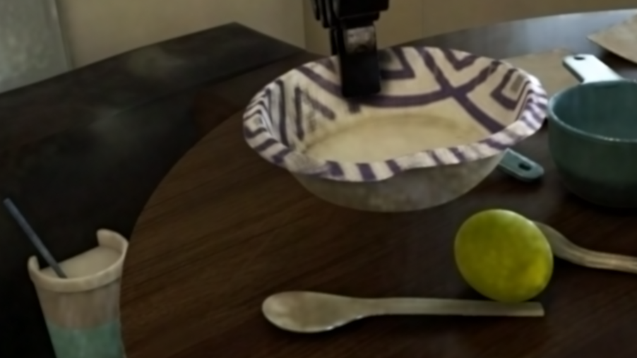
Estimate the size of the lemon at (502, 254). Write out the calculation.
Actual size: about 5.6 cm
Edges: (467, 219), (539, 292)
Size in the image = sqrt((539 - 467)^2 + (292 - 219)^2) = 103 px
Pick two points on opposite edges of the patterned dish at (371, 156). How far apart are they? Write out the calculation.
Actual size: about 14.0 cm
Edges: (243, 129), (538, 129)
Size in the image = 538 - 243 = 295 px
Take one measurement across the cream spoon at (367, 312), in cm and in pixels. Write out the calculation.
Actual size: about 14.7 cm
Edges: (263, 312), (543, 312)
Size in the image = 543 - 263 = 280 px
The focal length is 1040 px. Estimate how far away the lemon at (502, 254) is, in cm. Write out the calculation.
Distance from the camera = focal length * actual size / size in the image = 1040 * 5.6 / 103 = 56.5 cm
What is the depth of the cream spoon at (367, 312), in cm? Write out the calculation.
Distance from the camera = focal length * actual size / size in the image = 1040 * 14.7 / 280 = 54.6 cm
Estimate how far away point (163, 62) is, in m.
1.81
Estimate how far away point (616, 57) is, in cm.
83.5
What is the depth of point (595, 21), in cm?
90.9
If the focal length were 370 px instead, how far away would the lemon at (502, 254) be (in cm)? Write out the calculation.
Distance from the camera = focal length * actual size / size in the image = 370 * 5.6 / 103 = 20.1 cm
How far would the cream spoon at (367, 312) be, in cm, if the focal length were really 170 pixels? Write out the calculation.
Distance from the camera = focal length * actual size / size in the image = 170 * 14.7 / 280 = 8.9 cm
